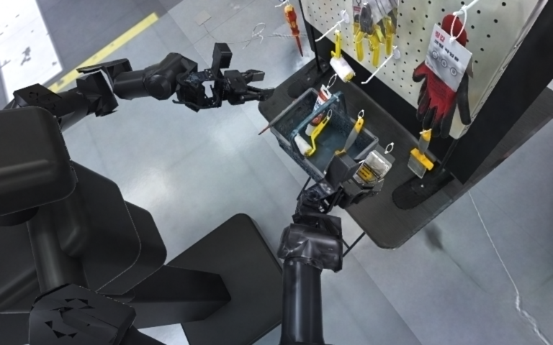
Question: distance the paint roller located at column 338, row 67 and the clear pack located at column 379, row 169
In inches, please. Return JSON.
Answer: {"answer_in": 13.9}

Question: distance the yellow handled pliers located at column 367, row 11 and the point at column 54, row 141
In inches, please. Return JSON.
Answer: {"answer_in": 20.7}

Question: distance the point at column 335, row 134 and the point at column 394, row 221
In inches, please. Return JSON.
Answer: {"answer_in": 14.2}

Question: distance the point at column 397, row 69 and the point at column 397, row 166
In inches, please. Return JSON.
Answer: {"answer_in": 14.6}

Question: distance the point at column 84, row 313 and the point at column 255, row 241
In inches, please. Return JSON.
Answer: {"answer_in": 46.9}

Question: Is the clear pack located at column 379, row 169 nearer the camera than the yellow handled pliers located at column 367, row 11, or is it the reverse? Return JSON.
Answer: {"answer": "yellow handled pliers"}

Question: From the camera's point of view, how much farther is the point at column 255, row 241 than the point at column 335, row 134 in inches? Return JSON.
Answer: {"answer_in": 18.1}

